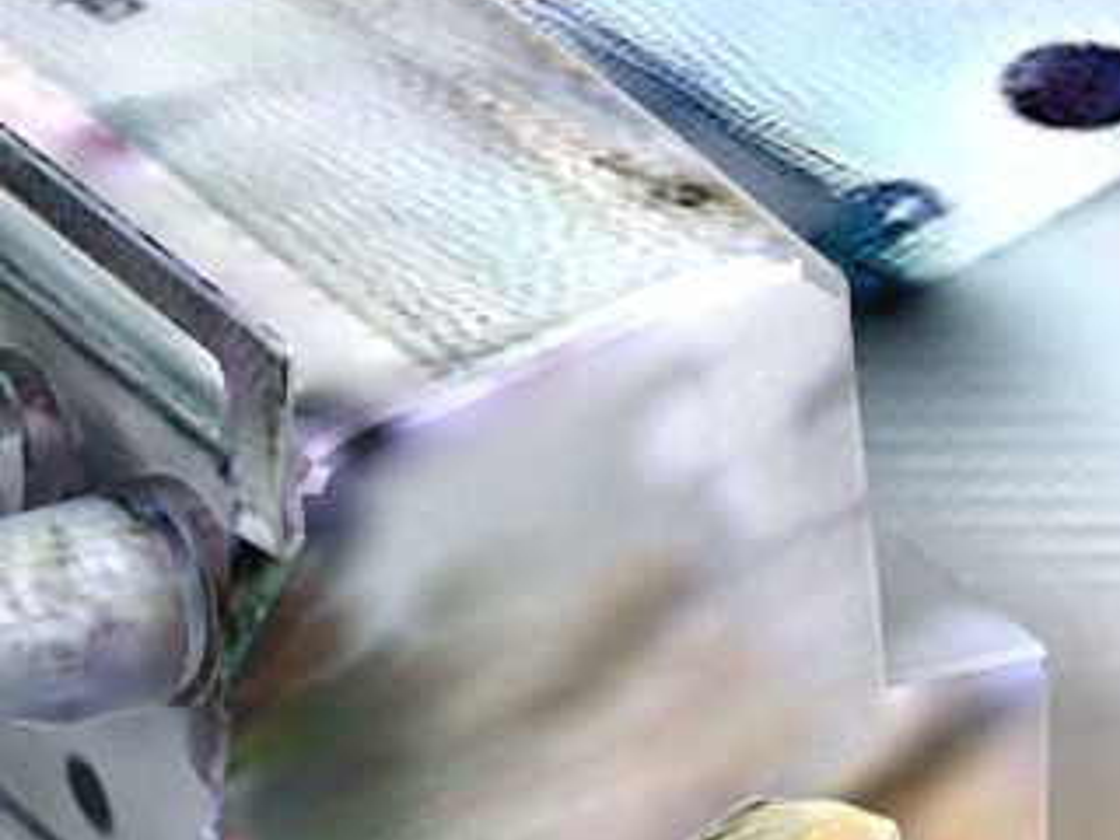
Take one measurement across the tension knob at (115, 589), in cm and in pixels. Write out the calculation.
Actual size ≈ 2.8 cm
Edges: (115, 487), (115, 717)
Size in pixels = 717 − 487 = 230 px
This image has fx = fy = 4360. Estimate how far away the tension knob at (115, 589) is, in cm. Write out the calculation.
Distance = focal length × actual size ÷ size in pixels = 4360 × 2.8 ÷ 230 = 53.1 cm
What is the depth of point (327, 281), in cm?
53.2
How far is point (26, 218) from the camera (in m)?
0.546
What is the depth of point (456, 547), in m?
0.531
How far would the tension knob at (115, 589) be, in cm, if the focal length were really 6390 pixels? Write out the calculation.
Distance = focal length × actual size ÷ size in pixels = 6390 × 2.8 ÷ 230 = 77.8 cm
